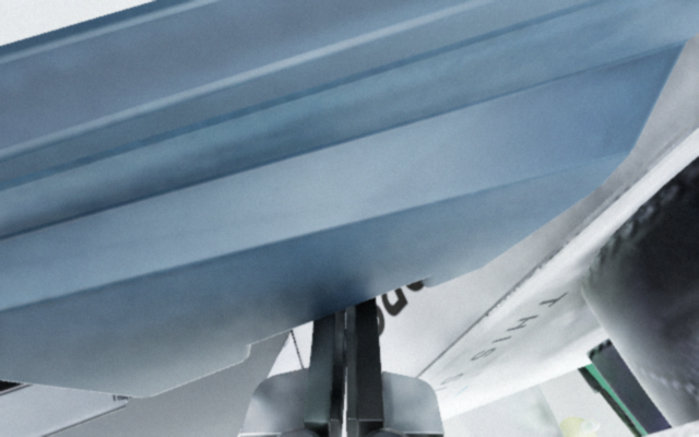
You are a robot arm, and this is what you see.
* **end effector lateral offset to the spot at pixel 225,386:** 9.8 cm to the left
* **jaw tips to the spot at pixel 229,432 forward along the gripper's pointing direction:** 12.9 cm
* **the spot at pixel 506,267 distance from fingertips:** 7.4 cm
* **TCP to the spot at pixel 225,386 along tool axis:** 10.7 cm
